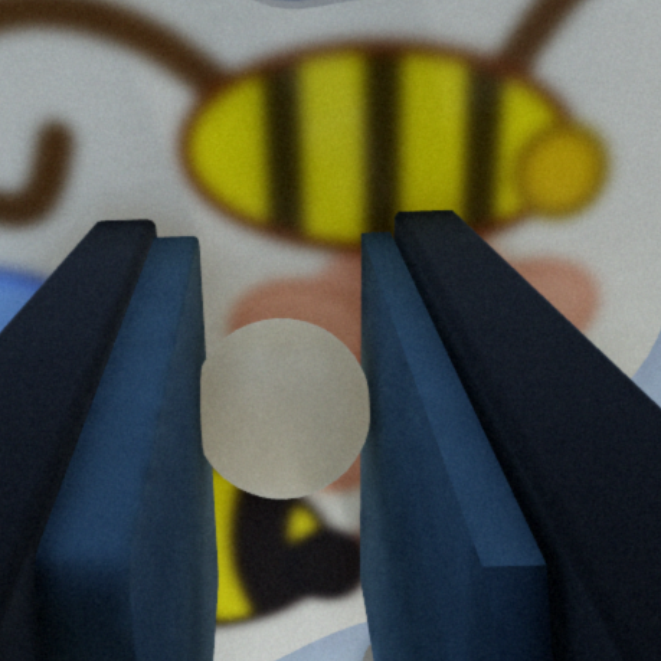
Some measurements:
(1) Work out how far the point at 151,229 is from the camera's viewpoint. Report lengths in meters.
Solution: The point at 151,229 sits about 0.063 meters away.
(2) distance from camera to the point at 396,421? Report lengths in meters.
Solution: Roughly 0.050 meters from the viewpoint.
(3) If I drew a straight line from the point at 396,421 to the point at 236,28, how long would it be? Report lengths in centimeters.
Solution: Straight line: 2.7 centimeters.
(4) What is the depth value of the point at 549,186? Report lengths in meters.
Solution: Looks like 0.066 meters.
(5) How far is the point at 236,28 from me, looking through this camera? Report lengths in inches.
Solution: The camera is 2.3 inches from the point at 236,28.
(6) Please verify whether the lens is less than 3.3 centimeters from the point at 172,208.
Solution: No
